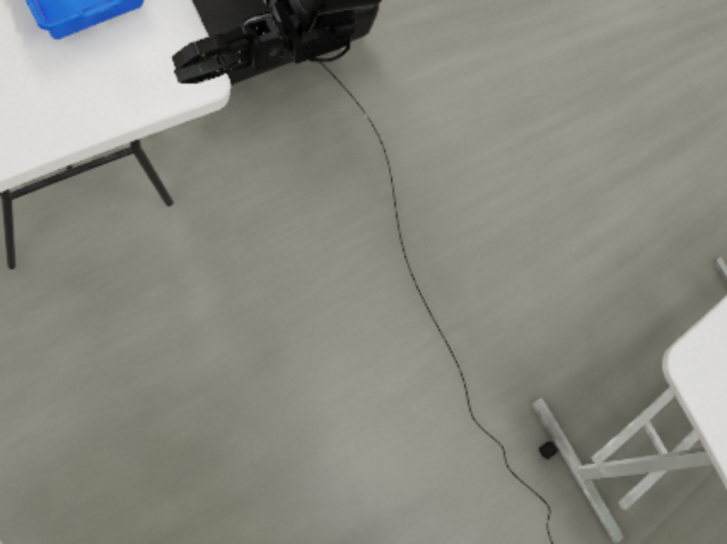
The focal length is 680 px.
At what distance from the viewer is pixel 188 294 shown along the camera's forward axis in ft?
5.92

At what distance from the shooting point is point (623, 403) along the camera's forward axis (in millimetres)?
2036

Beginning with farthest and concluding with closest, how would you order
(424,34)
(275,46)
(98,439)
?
1. (424,34)
2. (98,439)
3. (275,46)

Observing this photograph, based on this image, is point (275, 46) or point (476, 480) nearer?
point (275, 46)

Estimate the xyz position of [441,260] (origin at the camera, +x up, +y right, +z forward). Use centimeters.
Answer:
(3.5, 23.3, 203.2)

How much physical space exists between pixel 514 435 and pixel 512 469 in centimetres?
10.1

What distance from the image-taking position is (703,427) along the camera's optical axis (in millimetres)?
1224

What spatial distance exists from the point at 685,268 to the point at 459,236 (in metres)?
0.89

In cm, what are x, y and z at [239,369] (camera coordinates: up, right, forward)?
(-26.0, -32.8, 177.8)

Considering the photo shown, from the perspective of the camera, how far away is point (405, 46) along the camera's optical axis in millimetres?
2261

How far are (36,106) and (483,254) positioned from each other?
1396mm

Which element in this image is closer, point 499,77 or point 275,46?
point 275,46

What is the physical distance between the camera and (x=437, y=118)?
219.6 centimetres

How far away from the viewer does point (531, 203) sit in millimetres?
2182

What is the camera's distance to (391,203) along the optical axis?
6.725ft

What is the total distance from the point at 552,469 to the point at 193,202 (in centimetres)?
130.4

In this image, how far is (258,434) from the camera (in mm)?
1736
